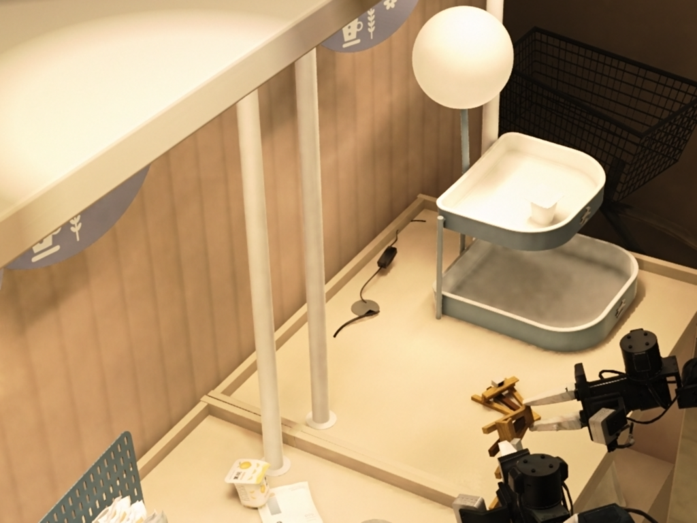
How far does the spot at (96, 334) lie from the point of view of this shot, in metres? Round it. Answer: 2.1 m
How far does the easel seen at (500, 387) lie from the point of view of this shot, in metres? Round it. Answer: 2.5 m
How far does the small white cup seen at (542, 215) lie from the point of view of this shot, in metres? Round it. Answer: 2.6 m
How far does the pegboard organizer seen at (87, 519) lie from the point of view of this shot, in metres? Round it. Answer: 1.8 m
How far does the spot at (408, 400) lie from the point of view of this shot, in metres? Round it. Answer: 2.5 m
